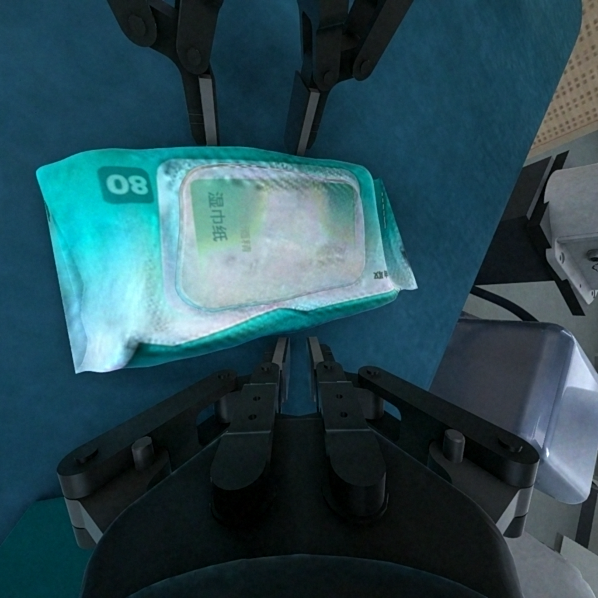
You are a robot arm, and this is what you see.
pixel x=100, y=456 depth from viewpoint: 7 centimetres
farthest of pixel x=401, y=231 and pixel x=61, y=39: pixel x=401, y=231
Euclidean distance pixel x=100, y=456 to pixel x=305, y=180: 13 centimetres
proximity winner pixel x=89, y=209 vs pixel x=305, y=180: pixel x=89, y=209
